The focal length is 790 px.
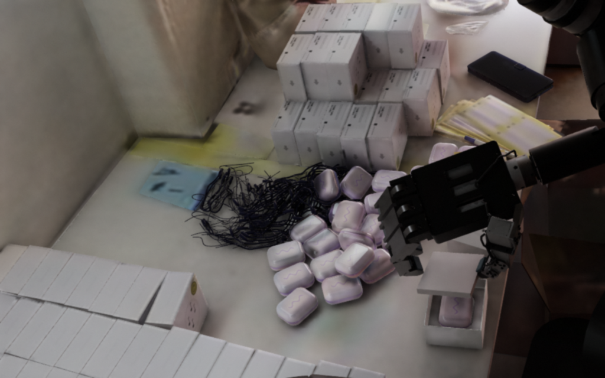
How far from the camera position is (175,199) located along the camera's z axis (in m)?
1.51

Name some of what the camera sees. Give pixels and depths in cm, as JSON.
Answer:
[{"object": "white box lid", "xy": [446, 269], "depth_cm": 114.6}]

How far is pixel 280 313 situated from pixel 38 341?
14.54 inches

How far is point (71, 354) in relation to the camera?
3.822ft

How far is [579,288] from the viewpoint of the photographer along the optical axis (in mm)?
1649

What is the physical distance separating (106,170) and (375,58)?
587 millimetres

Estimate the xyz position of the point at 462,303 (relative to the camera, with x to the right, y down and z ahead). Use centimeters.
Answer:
(23.7, 17.0, 116.7)

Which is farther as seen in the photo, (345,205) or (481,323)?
(345,205)

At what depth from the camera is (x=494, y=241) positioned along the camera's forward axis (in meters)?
1.01

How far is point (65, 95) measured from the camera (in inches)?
57.75

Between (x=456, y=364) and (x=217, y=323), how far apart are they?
15.21 inches

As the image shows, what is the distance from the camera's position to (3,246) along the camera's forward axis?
53.88 inches

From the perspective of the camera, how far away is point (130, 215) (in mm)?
1508

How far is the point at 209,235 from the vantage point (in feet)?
4.59

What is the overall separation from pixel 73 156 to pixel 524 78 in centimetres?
89.7

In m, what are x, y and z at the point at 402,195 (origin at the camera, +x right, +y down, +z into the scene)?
(0.133, 0.008, 1.057)

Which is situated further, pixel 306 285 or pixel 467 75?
pixel 467 75
